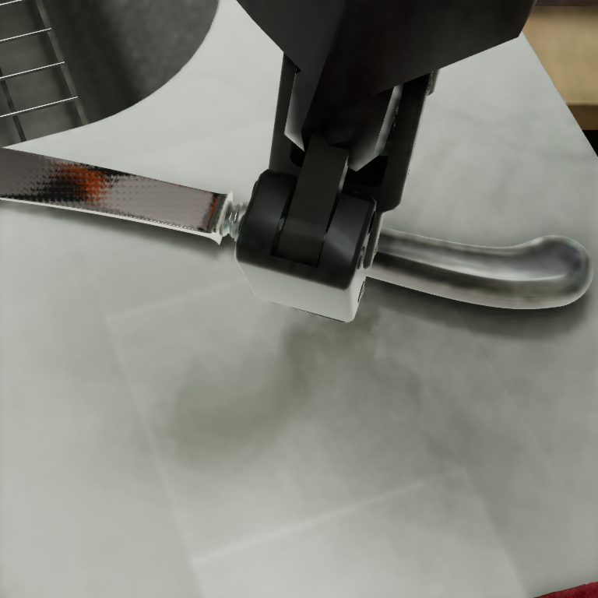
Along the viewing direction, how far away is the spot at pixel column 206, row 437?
39.3 cm.
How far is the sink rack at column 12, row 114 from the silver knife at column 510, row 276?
38.0 cm.
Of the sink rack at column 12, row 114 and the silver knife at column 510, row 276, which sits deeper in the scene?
The sink rack.
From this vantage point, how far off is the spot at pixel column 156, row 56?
64.3 cm.
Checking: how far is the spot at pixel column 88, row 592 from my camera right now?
36.8 cm.
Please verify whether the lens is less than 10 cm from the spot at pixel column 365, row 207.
No.
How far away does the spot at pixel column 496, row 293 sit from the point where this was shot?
40.9 cm.
